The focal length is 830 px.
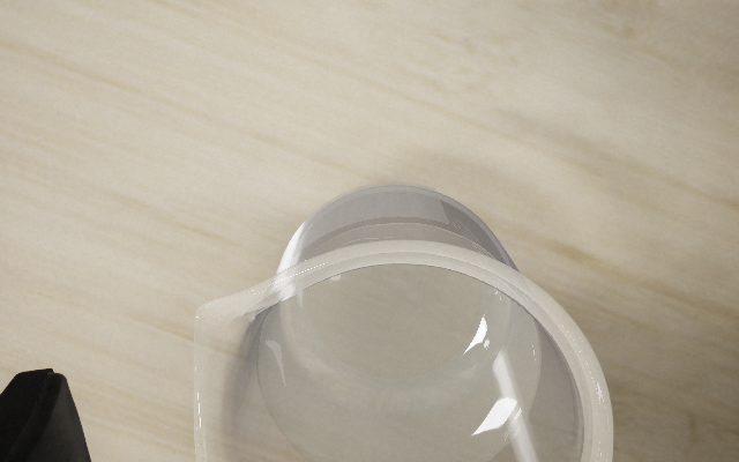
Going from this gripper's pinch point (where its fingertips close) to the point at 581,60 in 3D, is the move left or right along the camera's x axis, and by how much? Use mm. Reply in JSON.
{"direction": "right", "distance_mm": 30}

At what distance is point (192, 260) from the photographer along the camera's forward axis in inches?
6.05

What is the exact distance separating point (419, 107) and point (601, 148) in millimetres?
34

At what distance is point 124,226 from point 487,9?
0.250 ft

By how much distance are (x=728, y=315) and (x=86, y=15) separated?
12.9 centimetres

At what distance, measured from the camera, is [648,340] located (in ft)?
0.513

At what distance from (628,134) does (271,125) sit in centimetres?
6.4

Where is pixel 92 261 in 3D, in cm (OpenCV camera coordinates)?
(-5.1, 0.6, 15.4)

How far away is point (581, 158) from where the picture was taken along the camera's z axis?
0.490 feet

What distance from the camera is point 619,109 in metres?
0.148

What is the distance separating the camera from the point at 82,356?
15.8 centimetres

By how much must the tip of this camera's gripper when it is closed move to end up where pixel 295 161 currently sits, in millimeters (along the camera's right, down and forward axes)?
(-21, -34, 48)

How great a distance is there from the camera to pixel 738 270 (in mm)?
154

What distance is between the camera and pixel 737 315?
155mm

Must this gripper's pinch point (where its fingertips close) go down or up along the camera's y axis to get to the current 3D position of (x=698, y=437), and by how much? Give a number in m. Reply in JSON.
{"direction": "down", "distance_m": 0.019}

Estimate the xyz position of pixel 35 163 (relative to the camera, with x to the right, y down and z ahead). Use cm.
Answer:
(-6.1, -1.2, 15.0)

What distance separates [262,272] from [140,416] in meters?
0.038

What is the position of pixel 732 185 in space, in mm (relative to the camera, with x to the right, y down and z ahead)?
(66, -8, 150)

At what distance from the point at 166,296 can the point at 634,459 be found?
95mm

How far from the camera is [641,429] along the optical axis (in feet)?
0.525

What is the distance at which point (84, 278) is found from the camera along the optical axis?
155 millimetres

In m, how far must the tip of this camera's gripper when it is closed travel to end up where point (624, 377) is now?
0.070
